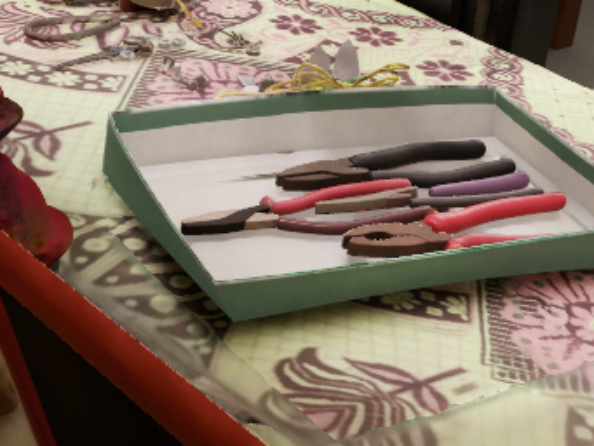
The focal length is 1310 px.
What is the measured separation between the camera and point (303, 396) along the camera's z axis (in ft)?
2.582

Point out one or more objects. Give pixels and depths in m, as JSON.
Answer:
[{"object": "red handled pliers", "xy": [229, 220], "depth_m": 0.936}]

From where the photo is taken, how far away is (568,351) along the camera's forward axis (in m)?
0.864

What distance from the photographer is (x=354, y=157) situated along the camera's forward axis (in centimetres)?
103.7

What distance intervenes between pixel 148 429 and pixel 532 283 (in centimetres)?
49.0

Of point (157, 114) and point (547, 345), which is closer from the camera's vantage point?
point (547, 345)

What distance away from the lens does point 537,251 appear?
91.2 centimetres

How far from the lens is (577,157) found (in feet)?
3.377

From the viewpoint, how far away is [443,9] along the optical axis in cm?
285.7

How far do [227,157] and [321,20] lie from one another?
37.1cm

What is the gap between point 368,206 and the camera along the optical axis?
3.225 ft

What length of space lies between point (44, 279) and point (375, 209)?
1.618ft

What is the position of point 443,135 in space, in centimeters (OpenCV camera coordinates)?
(12.7, -7.6, 113.3)

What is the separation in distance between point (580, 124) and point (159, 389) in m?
0.820

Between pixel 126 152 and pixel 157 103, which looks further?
pixel 157 103

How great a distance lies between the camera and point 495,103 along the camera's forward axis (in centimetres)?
113.9

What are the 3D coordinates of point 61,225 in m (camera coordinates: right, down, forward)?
(-0.148, 0.002, 0.825)

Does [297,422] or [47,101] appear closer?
[297,422]
